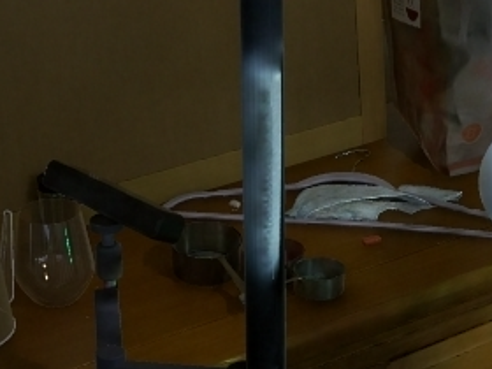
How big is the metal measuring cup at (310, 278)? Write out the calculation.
True size ≈ 6.0 cm
Opposite edges: (291, 278), (343, 278)
Size in pixels = 343 − 291 = 52 px
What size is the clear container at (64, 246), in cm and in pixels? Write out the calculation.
True size ≈ 12.4 cm
Opposite edges: (54, 198), (54, 307)
Size in pixels = 307 − 198 = 109 px
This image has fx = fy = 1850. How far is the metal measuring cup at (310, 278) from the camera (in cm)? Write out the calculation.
Depth = focal length × true size ÷ size in pixels = 1850 × 6.0 ÷ 52 = 213.5 cm
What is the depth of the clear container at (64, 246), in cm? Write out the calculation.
Depth = focal length × true size ÷ size in pixels = 1850 × 12.4 ÷ 109 = 210.5 cm
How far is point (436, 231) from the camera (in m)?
2.281
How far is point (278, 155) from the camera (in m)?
1.559
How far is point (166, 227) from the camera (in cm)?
175.3
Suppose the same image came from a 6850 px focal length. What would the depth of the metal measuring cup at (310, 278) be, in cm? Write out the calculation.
Depth = focal length × true size ÷ size in pixels = 6850 × 6.0 ÷ 52 = 790.4 cm
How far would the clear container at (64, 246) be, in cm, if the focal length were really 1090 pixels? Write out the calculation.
Depth = focal length × true size ÷ size in pixels = 1090 × 12.4 ÷ 109 = 124.0 cm
